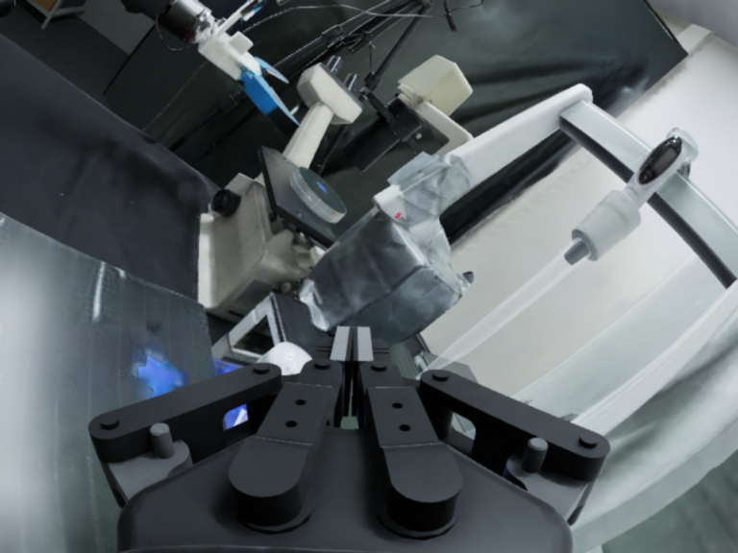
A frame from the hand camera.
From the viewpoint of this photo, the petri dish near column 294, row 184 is 18.0 in away.
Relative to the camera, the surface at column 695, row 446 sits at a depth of 6.2 in.
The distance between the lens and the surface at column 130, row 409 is 2.9 in.
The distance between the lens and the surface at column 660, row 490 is 6.4 in.
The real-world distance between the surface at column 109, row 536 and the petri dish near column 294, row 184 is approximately 16.9 in.
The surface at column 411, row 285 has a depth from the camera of 12.9 in.
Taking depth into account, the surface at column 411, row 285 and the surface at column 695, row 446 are 10.7 in apart.
